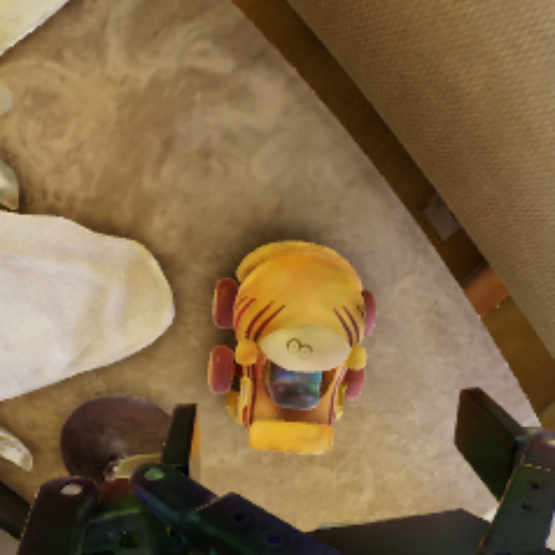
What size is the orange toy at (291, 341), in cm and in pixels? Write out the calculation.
Physical size ≈ 12.0 cm
Opposite edges: (282, 452), (300, 243)
Size in the image = √((300 - 282)² + (452 - 243)²) = 210 px
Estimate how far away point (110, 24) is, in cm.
27.1
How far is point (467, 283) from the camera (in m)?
0.94
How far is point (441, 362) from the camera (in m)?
0.35
